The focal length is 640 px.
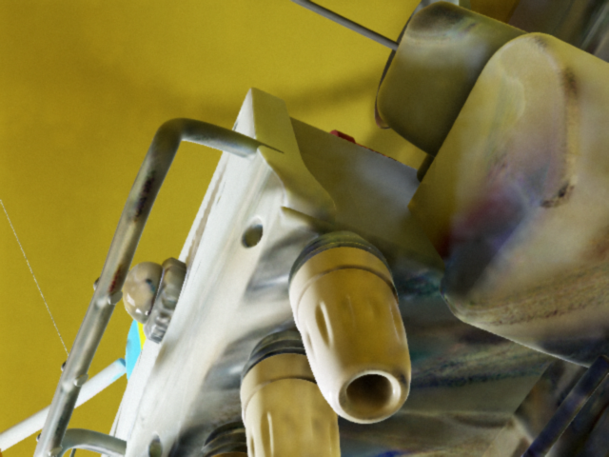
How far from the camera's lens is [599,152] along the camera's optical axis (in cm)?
12.9

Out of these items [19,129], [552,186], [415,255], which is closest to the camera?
[552,186]

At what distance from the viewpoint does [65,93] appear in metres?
0.505

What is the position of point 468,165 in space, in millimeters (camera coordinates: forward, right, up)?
(158, 41, 16)

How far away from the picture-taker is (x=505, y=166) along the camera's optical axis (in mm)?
143

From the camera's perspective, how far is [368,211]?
16.2cm

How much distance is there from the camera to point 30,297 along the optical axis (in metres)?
0.576

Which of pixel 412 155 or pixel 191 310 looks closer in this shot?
pixel 191 310

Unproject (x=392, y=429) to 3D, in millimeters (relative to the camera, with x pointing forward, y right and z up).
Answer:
(169, 23, -53)

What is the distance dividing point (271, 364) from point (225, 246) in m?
0.035

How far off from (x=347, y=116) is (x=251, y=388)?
0.421m

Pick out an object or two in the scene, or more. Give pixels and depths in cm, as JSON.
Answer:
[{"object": "sewing machine tension knob", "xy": [374, 387], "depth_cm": 11.3}]

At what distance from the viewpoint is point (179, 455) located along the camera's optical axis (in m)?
0.166

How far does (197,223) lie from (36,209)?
0.368 m

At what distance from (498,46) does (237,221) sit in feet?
0.281

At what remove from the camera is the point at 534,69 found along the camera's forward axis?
0.146 metres

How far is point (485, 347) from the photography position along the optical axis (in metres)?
0.160

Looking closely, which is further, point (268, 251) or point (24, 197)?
point (24, 197)
